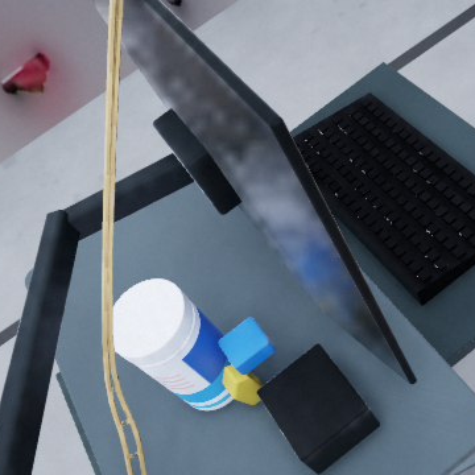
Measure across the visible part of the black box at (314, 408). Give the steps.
Real span ≈ 12.5 cm
Edges: (284, 369), (348, 451)
Apparent span = √((348 - 284)² + (451 - 369)²) = 104 px
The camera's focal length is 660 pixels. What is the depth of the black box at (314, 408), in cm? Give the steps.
Depth = focal length · real span / apparent span = 660 · 12.5 / 104 = 79.3 cm
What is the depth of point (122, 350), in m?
0.769
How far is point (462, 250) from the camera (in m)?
0.996
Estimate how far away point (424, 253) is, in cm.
101.2
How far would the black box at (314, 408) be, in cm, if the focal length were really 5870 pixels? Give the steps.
Depth = focal length · real span / apparent span = 5870 · 12.5 / 104 = 705.5 cm
